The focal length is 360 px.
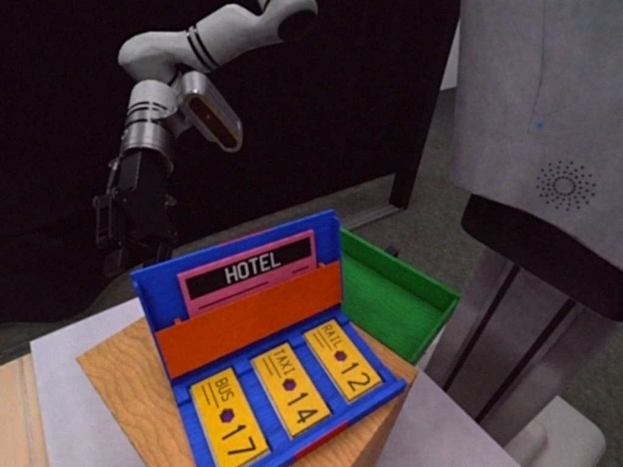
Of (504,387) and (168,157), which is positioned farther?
(504,387)

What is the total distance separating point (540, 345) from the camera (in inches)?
20.59

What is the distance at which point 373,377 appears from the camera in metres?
0.320

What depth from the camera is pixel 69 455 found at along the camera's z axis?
0.457 meters

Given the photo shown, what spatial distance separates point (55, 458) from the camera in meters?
0.453

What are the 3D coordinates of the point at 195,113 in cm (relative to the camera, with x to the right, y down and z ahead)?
(-12.9, -13.4, 39.8)

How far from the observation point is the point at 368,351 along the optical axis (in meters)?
0.345

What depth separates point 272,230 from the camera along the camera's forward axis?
30.3 cm

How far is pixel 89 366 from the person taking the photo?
32.2 centimetres

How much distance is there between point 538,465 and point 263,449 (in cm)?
80.0

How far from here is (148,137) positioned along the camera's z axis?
39.8cm

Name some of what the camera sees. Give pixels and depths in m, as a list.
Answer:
- rail ticket [327,343]: 0.344 m
- taxi ticket [275,366]: 0.323 m
- folder [155,286]: 0.267 m

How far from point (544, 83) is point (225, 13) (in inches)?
15.33

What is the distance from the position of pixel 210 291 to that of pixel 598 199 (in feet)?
0.972

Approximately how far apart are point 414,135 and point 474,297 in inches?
50.87

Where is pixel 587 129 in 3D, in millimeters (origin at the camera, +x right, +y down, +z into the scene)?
(186, -70, 241)

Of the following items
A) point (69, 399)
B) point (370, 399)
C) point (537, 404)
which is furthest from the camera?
point (537, 404)

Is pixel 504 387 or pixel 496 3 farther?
pixel 504 387
